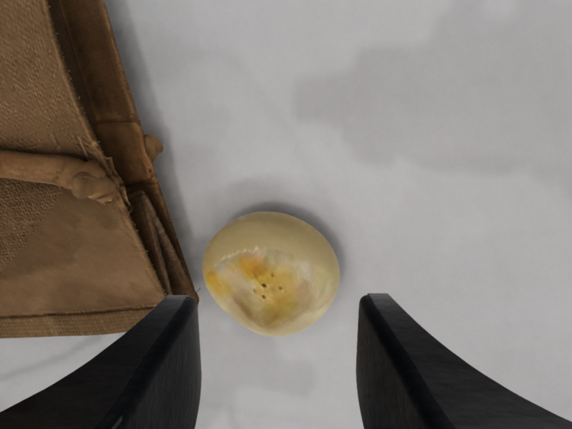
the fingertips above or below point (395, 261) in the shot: below
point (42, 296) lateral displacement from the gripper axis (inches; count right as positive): -5.8
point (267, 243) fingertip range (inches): 6.3
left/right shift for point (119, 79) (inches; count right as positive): -3.5
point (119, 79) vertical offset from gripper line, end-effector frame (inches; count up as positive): 1.6
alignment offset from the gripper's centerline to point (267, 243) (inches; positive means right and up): -0.3, -1.6
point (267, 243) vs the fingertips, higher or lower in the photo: higher
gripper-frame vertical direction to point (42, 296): down
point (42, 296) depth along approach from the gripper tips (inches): 7.3
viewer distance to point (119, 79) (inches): 11.0
